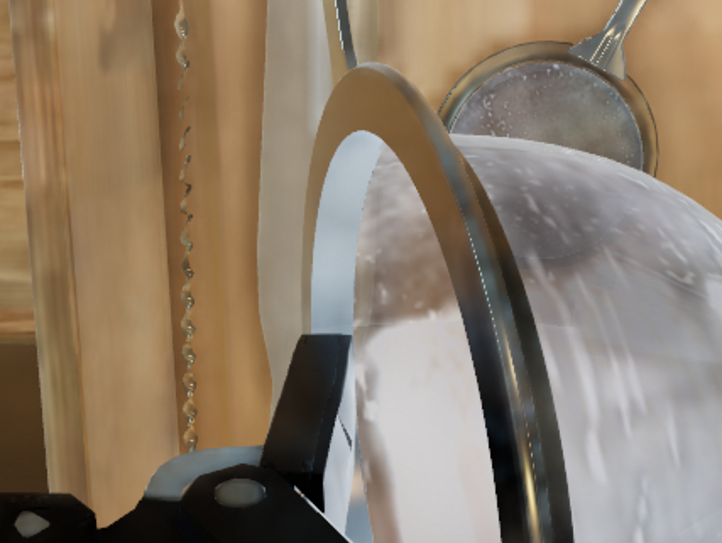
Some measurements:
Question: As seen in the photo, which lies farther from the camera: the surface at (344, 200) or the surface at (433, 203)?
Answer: surface at (344, 200)

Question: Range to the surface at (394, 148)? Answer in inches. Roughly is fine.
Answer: 5

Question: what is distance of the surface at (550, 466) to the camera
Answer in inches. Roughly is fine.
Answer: 4

